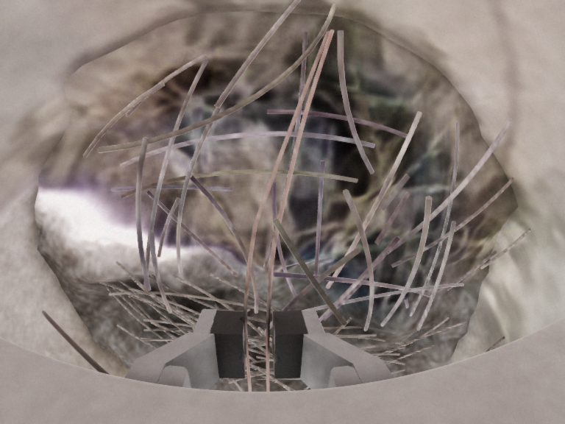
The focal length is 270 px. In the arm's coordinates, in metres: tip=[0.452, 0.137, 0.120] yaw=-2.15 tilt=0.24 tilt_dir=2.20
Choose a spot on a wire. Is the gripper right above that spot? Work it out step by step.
Wire: pixel (274, 133)
Spot straight below the gripper: (267, 262)
Offset right in the picture ~ 0.002 m
Offset up in the picture ~ 0.062 m
Picture right, in the arm's axes = (cos(yaw), sin(yaw)) = (cos(-2.15), sin(-2.15)) = (-0.547, -0.837)
Picture up, in the arm's axes = (-sin(yaw), cos(yaw)) = (0.837, -0.547)
Move = offset right * picture right + offset up * picture up = 0.002 * (-0.547, -0.837) + 0.062 * (0.837, -0.547) = (0.051, -0.036) m
Target = tip + move = (0.452, 0.137) + (0.051, -0.036) = (0.503, 0.101) m
Length of the move = sqrt(0.051**2 + (-0.036)**2) = 0.062 m
Lined up (within 0.02 m)? 0.062 >= 0.02, so no
